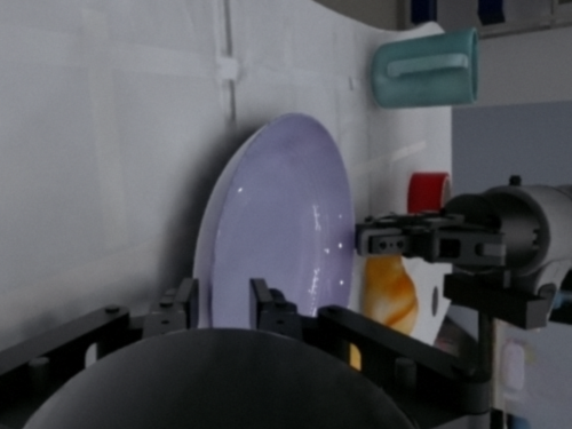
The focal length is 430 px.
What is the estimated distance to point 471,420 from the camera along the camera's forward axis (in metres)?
0.110

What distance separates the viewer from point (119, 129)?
17.9 centimetres

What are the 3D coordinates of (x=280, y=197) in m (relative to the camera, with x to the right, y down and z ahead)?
(-0.005, -0.013, 0.305)

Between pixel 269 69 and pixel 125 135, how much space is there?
0.140m

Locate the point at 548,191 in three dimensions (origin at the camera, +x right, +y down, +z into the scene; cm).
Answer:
(24.3, -2.4, 43.9)

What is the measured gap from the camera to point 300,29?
1.075ft

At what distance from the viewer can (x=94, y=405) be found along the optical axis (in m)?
0.049

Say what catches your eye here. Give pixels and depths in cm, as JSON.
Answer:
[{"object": "teal mug", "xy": [437, 76], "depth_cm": 44.2}]

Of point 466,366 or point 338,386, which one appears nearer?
point 338,386

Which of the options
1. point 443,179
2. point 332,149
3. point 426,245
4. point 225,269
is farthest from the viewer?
point 443,179

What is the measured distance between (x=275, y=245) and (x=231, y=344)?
241mm

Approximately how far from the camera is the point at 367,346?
5.26 inches

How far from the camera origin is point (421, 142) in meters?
0.731

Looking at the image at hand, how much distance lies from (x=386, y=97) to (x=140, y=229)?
359 mm

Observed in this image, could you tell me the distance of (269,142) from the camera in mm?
280

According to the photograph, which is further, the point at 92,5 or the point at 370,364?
the point at 92,5

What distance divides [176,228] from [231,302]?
66 millimetres

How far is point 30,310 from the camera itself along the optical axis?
149 millimetres
